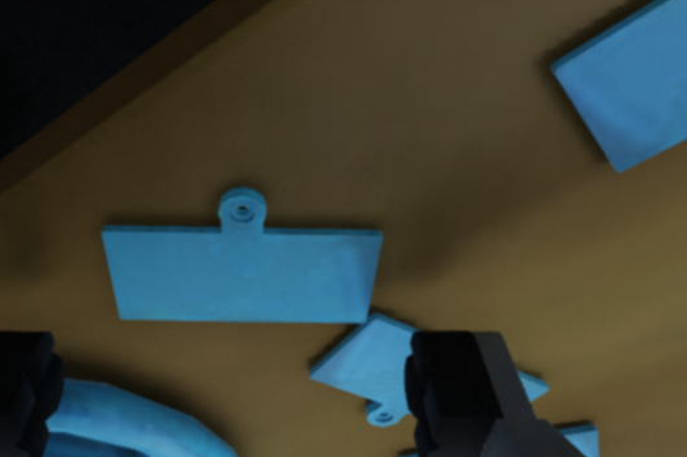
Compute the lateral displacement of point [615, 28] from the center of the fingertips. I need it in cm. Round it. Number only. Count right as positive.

+6

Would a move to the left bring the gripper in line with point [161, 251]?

Yes

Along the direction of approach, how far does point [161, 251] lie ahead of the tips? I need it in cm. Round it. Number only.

1

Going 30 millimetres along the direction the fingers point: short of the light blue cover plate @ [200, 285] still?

No

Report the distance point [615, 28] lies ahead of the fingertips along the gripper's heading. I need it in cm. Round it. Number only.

1

